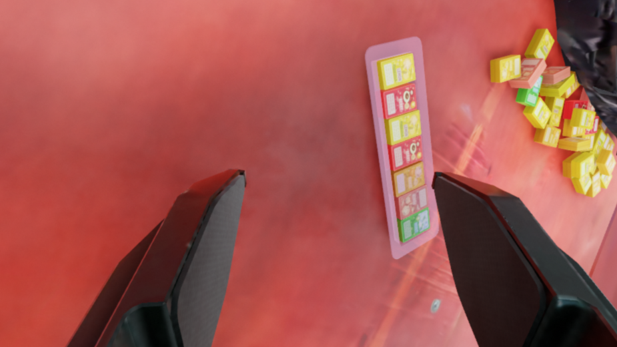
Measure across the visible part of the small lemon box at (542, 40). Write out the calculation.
Physical span: about 2.6 cm
Opposite edges: (534, 58), (548, 30)
Span in pixels = sqrt((548 - 534)^2 + (58 - 30)^2) = 31 px
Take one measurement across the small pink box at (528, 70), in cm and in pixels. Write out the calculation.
Physical span: about 2.7 cm
Opposite edges: (517, 87), (538, 58)
Span in pixels = sqrt((538 - 517)^2 + (87 - 58)^2) = 36 px
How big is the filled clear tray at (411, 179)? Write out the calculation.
Physical span: about 13.7 cm
Opposite edges: (392, 41), (419, 246)
Span in pixels = sqrt((419 - 392)^2 + (246 - 41)^2) = 207 px
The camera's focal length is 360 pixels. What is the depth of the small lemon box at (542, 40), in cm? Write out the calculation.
Depth = focal length * physical span / span in pixels = 360 * 2.6 / 31 = 30.2 cm
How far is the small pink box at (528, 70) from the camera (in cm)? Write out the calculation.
Depth = focal length * physical span / span in pixels = 360 * 2.7 / 36 = 27.0 cm
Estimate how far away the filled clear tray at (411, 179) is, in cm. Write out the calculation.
Depth = focal length * physical span / span in pixels = 360 * 13.7 / 207 = 23.8 cm
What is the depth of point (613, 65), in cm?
31.9
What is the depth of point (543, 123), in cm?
30.4
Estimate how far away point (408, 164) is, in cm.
22.8
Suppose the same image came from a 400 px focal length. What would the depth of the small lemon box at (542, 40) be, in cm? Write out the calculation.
Depth = focal length * physical span / span in pixels = 400 * 2.6 / 31 = 33.5 cm
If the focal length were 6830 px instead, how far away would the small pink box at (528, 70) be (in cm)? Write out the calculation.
Depth = focal length * physical span / span in pixels = 6830 * 2.7 / 36 = 512.2 cm
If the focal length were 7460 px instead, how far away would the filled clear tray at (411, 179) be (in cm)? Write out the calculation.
Depth = focal length * physical span / span in pixels = 7460 * 13.7 / 207 = 493.7 cm
